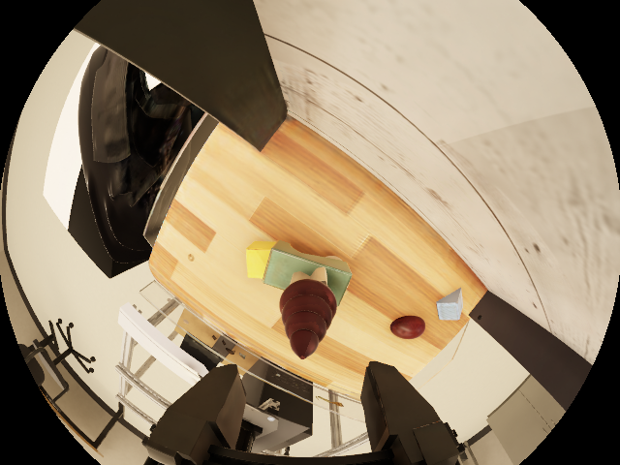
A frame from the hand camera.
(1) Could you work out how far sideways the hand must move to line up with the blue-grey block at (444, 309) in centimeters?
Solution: Right: 16.4 cm
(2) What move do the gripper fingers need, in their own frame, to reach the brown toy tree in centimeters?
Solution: Right: 0.1 cm, then up: 1.8 cm, then forward: 2.0 cm
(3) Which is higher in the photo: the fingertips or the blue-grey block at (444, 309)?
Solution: The blue-grey block at (444, 309)
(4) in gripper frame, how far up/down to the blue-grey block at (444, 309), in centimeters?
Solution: Down: 5.0 cm
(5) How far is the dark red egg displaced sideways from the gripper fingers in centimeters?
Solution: Right: 11.0 cm
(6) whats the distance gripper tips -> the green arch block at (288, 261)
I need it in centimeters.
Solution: 8.9 cm
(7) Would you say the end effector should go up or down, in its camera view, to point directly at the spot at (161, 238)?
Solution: Up
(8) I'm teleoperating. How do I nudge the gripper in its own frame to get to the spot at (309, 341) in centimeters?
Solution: Right: 0.3 cm, then up: 1.5 cm, then forward: 1.1 cm
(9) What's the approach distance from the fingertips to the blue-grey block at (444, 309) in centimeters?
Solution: 13.1 cm
